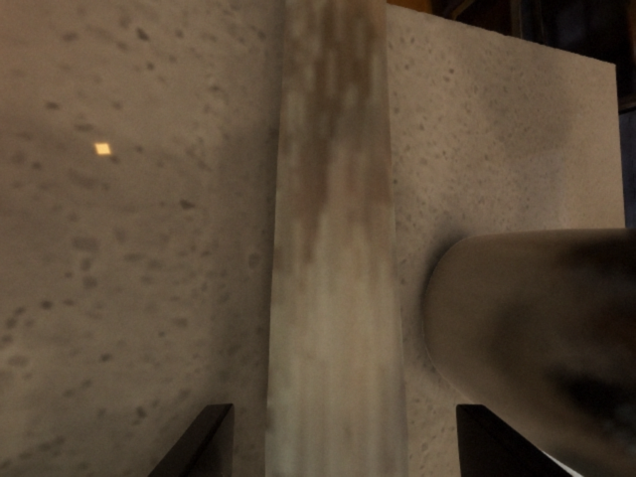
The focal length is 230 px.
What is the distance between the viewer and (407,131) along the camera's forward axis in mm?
106

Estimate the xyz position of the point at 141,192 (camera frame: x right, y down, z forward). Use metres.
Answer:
(-0.049, -0.013, 0.064)

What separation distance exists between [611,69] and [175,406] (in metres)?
0.41

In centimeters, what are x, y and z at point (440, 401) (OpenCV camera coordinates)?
(6.2, 8.3, 11.8)

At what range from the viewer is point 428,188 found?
113 millimetres

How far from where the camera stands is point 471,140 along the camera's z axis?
12.7 centimetres

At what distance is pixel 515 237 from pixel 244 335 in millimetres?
111

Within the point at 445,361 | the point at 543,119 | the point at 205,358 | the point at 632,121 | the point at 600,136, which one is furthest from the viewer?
the point at 632,121

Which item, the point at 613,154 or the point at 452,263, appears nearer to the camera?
the point at 452,263

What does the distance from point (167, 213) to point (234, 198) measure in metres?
0.02

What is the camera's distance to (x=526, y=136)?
15.2cm

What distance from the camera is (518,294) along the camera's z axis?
2.98 inches

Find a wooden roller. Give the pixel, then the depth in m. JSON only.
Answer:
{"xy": [317, 340], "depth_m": 0.050}

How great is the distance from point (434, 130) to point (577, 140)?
0.17 meters

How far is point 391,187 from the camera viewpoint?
58mm

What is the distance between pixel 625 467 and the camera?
0.06 metres

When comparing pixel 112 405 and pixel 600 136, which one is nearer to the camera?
pixel 112 405

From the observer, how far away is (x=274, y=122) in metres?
0.08
